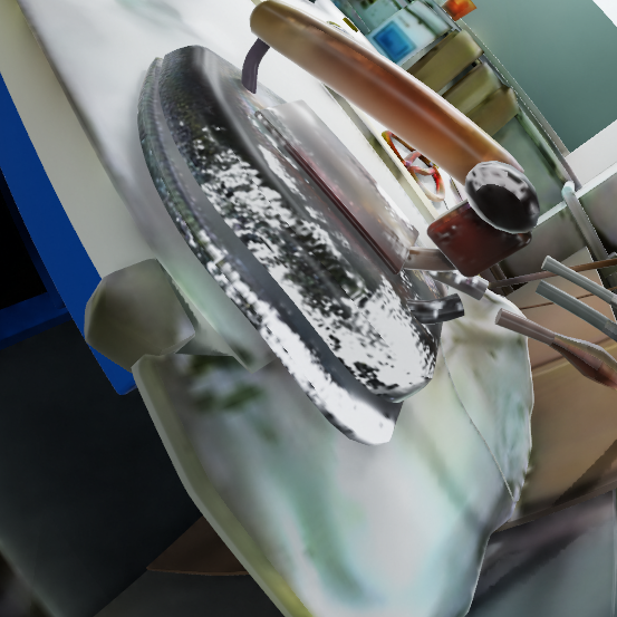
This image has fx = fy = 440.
Input: The spot at pixel x=360, y=487 and the spot at pixel x=58, y=553: which is further from the camera? Reply in plain English.
Output: the spot at pixel x=58, y=553
Input: The spot at pixel x=271, y=124 and the spot at pixel x=9, y=431: which is further from the camera? Reply in plain English.
Output: the spot at pixel x=9, y=431
Input: The spot at pixel x=537, y=550 and the spot at pixel x=597, y=79: which is further from the camera? Reply in plain English.
Output: the spot at pixel x=597, y=79
Input: How far off is the spot at pixel x=78, y=60 from whoever took this picture? Reply in plain English.
Output: Close to 193 mm.
